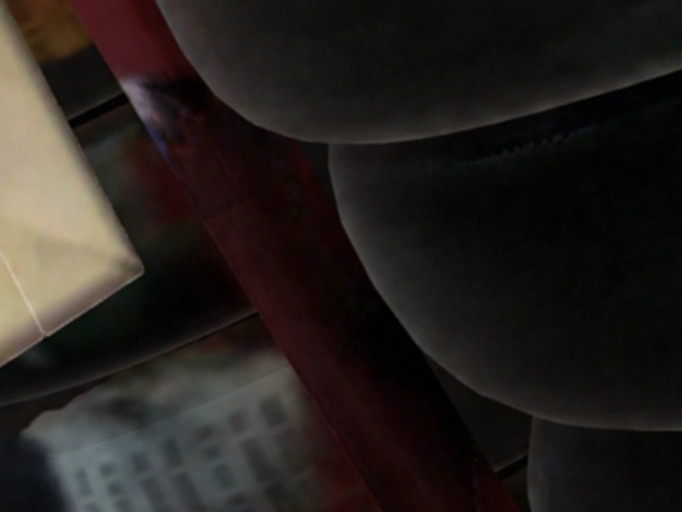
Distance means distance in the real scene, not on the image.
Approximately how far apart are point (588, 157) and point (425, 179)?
7.4 cm

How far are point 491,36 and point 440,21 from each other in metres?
0.014

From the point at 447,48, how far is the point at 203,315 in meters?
0.472

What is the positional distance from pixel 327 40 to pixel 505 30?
0.202 feet

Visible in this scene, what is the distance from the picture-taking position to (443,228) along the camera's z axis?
0.787 metres

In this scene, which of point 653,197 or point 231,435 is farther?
point 231,435

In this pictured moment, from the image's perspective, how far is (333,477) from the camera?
1137 millimetres

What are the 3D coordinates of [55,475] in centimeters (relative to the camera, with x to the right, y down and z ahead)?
(-11.7, 9.0, 119.3)

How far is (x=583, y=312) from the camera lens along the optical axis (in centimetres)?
75.2

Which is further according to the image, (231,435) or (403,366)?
(231,435)

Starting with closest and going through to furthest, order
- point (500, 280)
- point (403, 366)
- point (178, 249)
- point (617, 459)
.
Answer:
1. point (500, 280)
2. point (617, 459)
3. point (403, 366)
4. point (178, 249)

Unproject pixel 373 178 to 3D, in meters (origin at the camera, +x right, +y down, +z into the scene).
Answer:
(0.009, -0.022, 0.828)

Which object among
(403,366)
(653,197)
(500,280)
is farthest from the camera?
(403,366)

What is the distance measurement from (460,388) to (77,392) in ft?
0.612

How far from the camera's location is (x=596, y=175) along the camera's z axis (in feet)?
2.387

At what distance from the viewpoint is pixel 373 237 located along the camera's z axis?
2.750 ft

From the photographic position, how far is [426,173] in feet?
2.598

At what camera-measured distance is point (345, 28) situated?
2.262 feet

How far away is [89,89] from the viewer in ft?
3.604

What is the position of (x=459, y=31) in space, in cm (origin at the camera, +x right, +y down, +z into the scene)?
(2.7, -5.1, 66.1)

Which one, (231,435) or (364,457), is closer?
(364,457)

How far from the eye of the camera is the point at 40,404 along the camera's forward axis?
4.067 ft

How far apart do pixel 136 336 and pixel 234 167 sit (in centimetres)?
24.4
